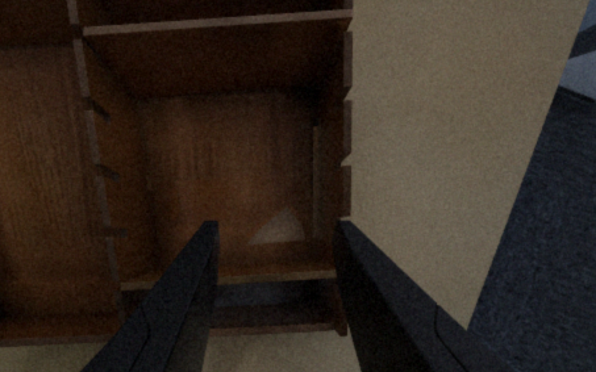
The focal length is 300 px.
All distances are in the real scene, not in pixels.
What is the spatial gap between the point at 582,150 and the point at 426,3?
3.901 ft

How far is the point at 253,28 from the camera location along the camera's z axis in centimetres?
10.8

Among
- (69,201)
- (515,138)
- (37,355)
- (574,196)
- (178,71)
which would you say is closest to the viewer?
(178,71)

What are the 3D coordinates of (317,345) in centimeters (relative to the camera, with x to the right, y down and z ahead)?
(1.0, 10.6, 20.2)

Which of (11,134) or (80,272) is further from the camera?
(80,272)

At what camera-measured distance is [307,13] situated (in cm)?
10.9

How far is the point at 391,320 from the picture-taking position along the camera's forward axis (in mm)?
65

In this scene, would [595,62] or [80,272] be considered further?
[595,62]

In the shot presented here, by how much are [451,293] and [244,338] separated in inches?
5.65

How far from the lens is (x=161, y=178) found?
0.513 feet

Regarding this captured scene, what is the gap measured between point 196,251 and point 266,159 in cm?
9.5

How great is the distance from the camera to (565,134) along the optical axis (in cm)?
114.1

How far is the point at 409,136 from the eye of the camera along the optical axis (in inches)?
9.37

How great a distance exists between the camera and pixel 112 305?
168 mm

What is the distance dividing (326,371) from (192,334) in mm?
168

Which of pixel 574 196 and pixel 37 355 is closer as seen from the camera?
pixel 37 355

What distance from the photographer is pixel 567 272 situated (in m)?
1.05

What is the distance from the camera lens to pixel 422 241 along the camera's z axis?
8.85 inches

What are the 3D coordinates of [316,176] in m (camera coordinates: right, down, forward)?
(0.008, -0.005, 0.176)

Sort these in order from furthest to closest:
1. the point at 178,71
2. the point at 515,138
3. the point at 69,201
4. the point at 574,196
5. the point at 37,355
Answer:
1. the point at 574,196
2. the point at 515,138
3. the point at 37,355
4. the point at 69,201
5. the point at 178,71

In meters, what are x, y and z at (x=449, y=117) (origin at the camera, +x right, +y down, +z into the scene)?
(0.108, -0.051, 0.245)

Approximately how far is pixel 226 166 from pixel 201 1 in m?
0.08

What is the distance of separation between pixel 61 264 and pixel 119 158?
0.301 feet
